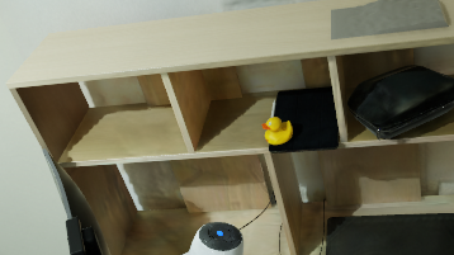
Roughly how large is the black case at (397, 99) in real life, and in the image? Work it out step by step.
True size ≈ 24.4 cm
Edge pixels: (356, 118), (450, 77)
Apparent size = √((450 - 356)² + (118 - 77)²) = 103 px
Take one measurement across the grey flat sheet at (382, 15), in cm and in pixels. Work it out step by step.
True size ≈ 25.2 cm
Edge pixels: (331, 22), (442, 9)
Apparent size = √((442 - 331)² + (22 - 9)²) = 112 px
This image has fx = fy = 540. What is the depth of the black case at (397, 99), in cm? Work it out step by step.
Depth = focal length · true size / apparent size = 540 · 24.4 / 103 = 127.9 cm
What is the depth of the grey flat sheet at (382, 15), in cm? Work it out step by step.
Depth = focal length · true size / apparent size = 540 · 25.2 / 112 = 121.5 cm
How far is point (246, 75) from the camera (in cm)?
160.0
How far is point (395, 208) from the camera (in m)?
1.727
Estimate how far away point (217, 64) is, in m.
1.237
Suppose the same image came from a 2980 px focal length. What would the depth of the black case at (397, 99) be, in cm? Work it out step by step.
Depth = focal length · true size / apparent size = 2980 · 24.4 / 103 = 705.9 cm
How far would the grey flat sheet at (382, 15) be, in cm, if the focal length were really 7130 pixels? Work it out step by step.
Depth = focal length · true size / apparent size = 7130 · 25.2 / 112 = 1604.2 cm
